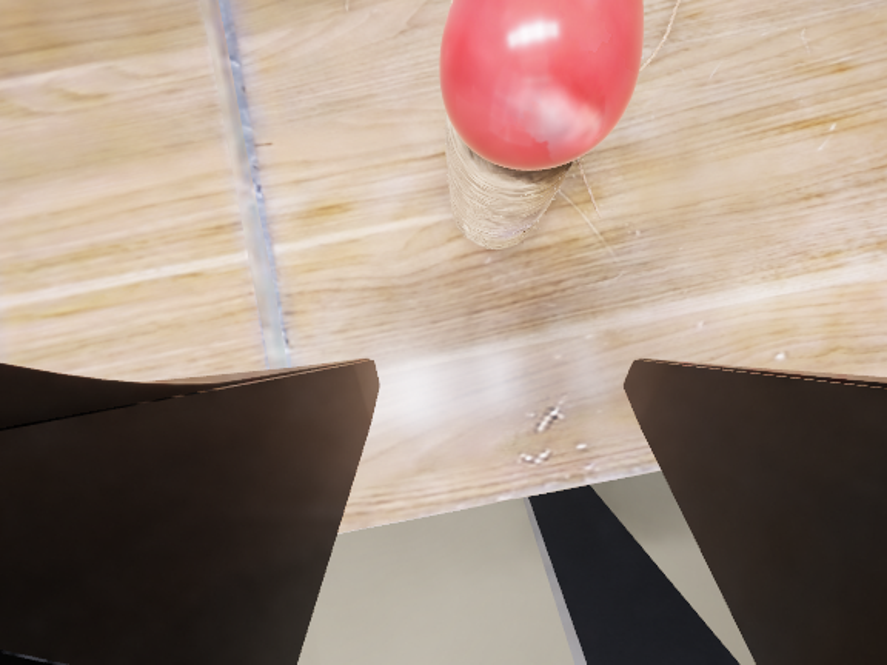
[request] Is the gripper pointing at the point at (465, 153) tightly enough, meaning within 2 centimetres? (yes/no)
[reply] no
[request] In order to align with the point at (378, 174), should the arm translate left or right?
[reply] left
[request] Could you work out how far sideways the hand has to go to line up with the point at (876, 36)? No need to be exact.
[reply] right 30 centimetres
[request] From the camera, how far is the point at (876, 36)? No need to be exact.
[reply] 28 centimetres
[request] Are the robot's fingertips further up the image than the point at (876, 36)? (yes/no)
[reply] no
